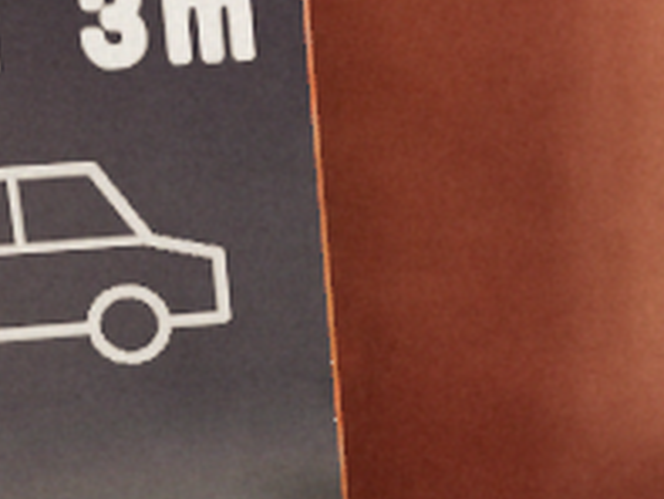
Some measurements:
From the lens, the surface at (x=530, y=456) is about nineteen centimetres away.
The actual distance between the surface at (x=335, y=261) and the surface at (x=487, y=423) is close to four centimetres.
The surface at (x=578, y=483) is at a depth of nineteen centimetres.
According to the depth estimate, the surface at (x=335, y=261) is eighteen centimetres from the camera.
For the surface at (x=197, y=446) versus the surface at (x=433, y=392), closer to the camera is the surface at (x=197, y=446).
